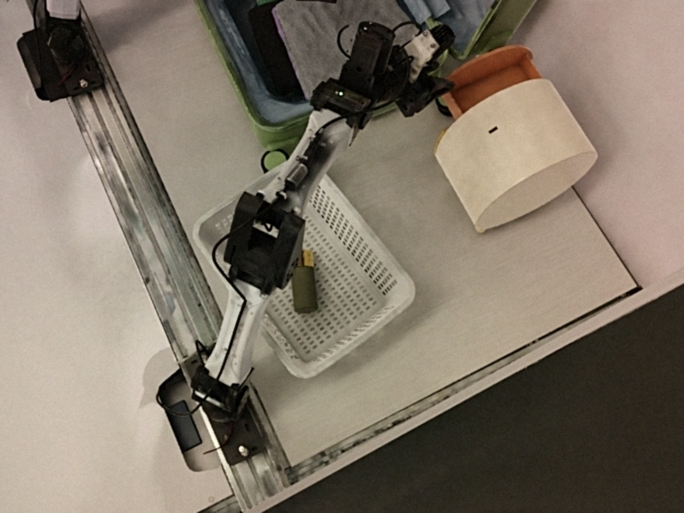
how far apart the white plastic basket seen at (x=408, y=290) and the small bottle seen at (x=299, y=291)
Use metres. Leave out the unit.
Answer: 0.20
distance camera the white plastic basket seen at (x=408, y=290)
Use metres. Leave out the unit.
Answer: 1.17
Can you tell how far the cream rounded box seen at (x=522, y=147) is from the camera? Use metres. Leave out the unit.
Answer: 1.10
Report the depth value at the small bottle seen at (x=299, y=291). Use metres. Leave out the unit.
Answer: 1.23
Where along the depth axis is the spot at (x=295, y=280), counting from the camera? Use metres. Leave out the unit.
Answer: 1.24
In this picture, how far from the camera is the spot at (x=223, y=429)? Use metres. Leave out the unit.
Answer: 1.16
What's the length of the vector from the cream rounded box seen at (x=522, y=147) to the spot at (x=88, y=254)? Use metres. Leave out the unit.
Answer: 0.81
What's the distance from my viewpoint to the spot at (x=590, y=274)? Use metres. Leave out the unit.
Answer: 1.31
